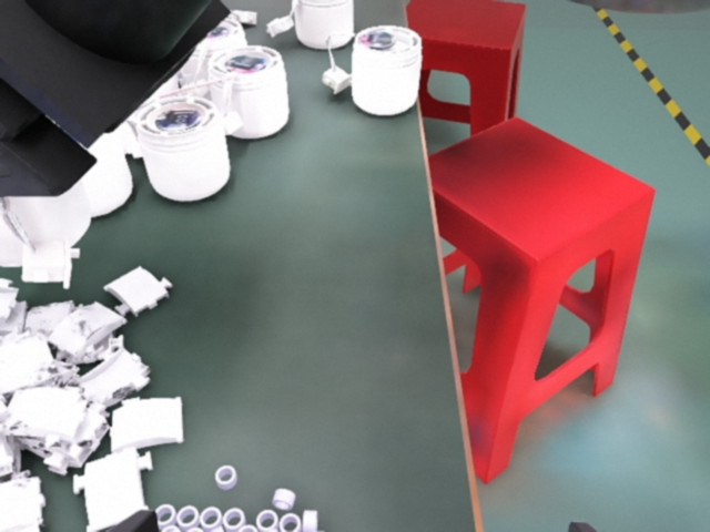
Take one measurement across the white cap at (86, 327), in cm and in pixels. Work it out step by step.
Physical span ≈ 3.1 cm
Edge pixels: (62, 352), (106, 308)
Span in the image = √((106 - 62)² + (352 - 308)²) = 62 px
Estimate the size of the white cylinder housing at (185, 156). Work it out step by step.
Physical span ≈ 6.9 cm
Edge pixels: (173, 97), (194, 200)
Span in the image = √((194 - 173)² + (200 - 97)²) = 105 px
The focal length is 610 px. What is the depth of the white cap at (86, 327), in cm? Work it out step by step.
Distance from the camera = focal length × physical span / span in the image = 610 × 3.1 / 62 = 30.5 cm
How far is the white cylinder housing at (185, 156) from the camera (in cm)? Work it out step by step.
Distance from the camera = focal length × physical span / span in the image = 610 × 6.9 / 105 = 40.1 cm
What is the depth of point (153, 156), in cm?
37.1
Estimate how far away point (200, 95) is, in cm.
46.4
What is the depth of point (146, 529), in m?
0.105
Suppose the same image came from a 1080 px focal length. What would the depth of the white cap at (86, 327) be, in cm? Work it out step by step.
Distance from the camera = focal length × physical span / span in the image = 1080 × 3.1 / 62 = 54.0 cm
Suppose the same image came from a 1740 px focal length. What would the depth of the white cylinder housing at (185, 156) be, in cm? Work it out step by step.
Distance from the camera = focal length × physical span / span in the image = 1740 × 6.9 / 105 = 114.3 cm
